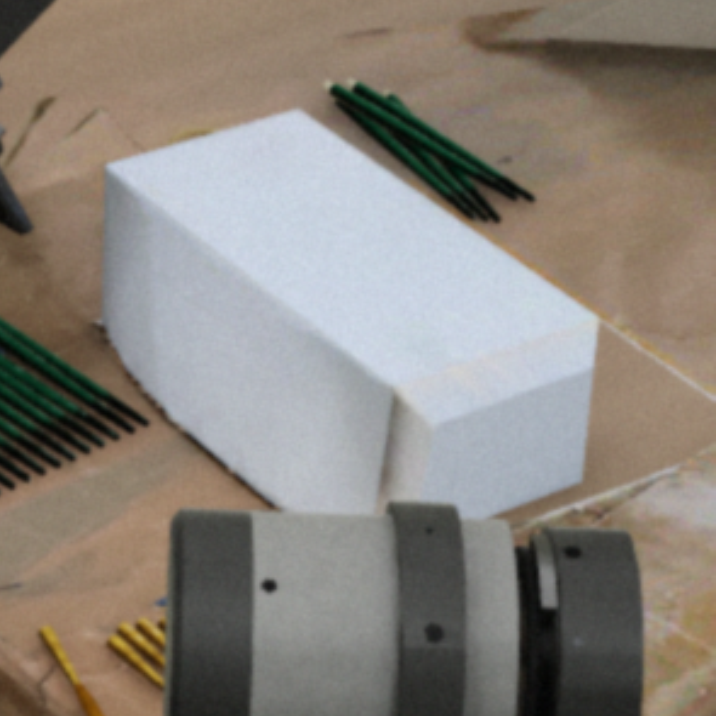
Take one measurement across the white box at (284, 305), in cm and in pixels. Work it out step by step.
Actual span ≈ 24.6 cm
Edges: (104, 180), (554, 492)
Apparent span = √((554 - 104)² + (492 - 180)²) = 548 px
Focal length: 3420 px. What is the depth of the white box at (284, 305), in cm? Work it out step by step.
Distance from the camera = focal length · actual span / apparent span = 3420 · 24.6 / 548 = 153.5 cm
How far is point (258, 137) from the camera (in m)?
1.570
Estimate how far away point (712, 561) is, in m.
1.420
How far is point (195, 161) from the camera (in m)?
1.550
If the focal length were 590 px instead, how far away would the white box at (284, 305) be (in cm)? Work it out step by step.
Distance from the camera = focal length · actual span / apparent span = 590 · 24.6 / 548 = 26.5 cm
